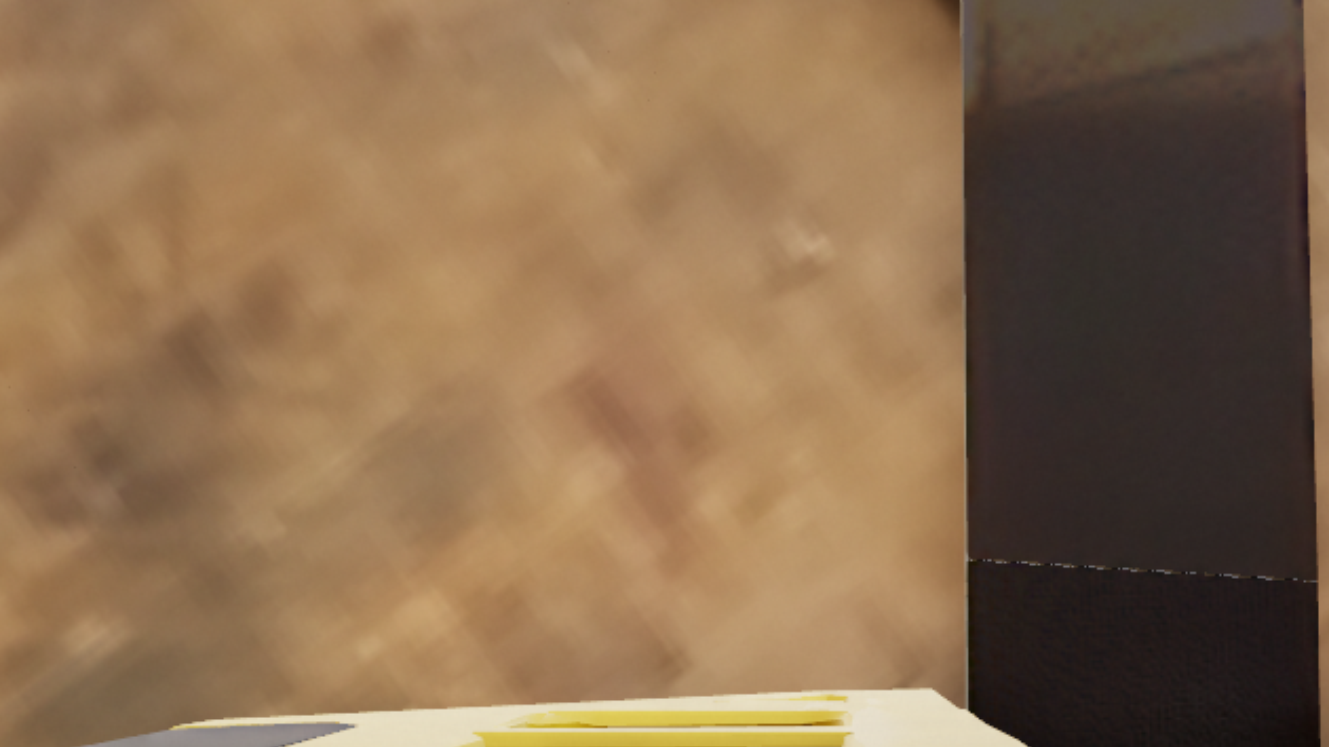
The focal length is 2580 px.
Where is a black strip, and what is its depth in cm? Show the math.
Position in the image: (1192, 311)
Edges: (964, 430), (1314, 424)
Size in pixels = sqrt((1314 - 964)**2 + (430 - 424)**2) = 350 px
Real size ~ 1.5 cm
Depth = focal length * real size / size in pixels = 2580 * 1.5 / 350 = 11.1 cm
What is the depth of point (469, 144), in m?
0.146
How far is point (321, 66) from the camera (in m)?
0.147
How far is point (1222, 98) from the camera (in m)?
0.113
